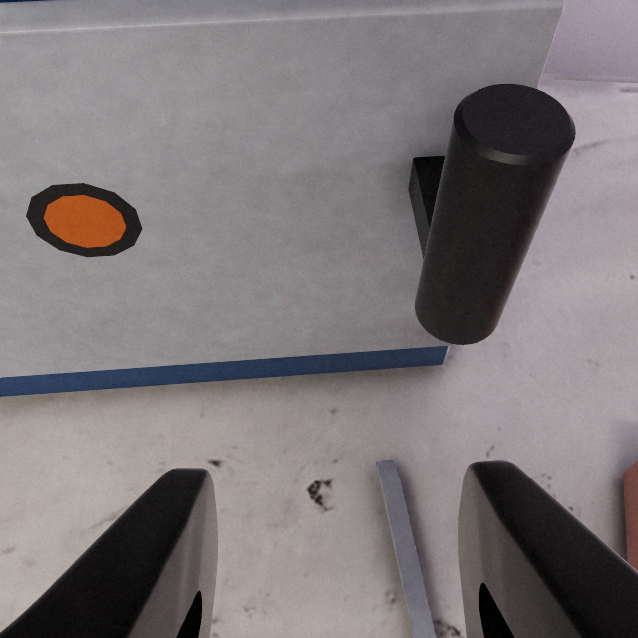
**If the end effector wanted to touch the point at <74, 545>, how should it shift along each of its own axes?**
79mm to the left; 101mm down; 84mm forward

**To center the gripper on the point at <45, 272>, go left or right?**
left

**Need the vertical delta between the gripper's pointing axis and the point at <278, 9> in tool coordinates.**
54mm up

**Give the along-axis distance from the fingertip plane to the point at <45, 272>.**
85mm

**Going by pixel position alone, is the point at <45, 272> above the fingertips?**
yes

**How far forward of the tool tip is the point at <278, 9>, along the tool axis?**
62mm

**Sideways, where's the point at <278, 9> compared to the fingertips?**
8mm to the left

